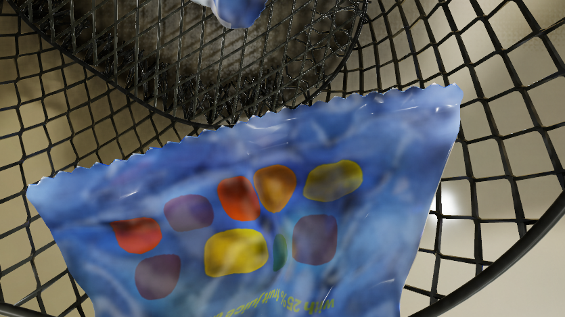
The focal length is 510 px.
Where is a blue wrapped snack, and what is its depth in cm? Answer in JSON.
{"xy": [275, 286], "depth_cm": 7.9}
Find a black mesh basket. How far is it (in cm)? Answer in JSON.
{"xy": [545, 221], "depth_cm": 11.2}
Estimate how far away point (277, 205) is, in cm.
8.1
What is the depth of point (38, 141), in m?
0.23
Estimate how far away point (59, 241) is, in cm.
8.6
